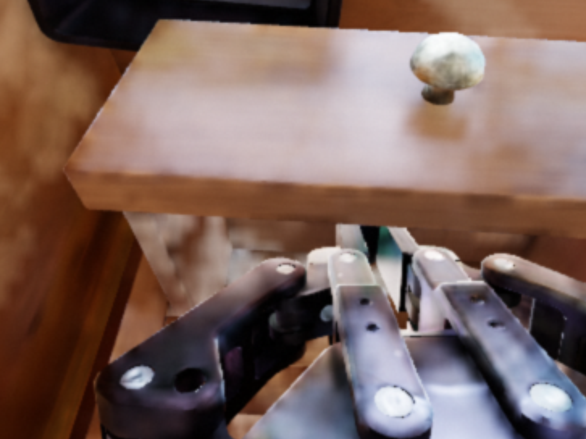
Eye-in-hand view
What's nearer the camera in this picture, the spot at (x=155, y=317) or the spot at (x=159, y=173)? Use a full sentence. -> Of the spot at (x=155, y=317) and the spot at (x=159, y=173), the lower depth value goes to the spot at (x=159, y=173).
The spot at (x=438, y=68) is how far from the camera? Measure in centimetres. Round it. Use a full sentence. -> The camera sees the spot at (x=438, y=68) at a depth of 11cm.
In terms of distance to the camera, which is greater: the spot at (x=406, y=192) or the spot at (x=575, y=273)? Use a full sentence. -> In this photo, of the spot at (x=406, y=192) and the spot at (x=575, y=273), the more distant one is the spot at (x=575, y=273).
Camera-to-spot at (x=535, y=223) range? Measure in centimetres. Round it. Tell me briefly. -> The spot at (x=535, y=223) is at a depth of 11cm.
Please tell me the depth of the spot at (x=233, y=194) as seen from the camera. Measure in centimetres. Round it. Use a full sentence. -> The picture puts the spot at (x=233, y=194) at a depth of 11cm.
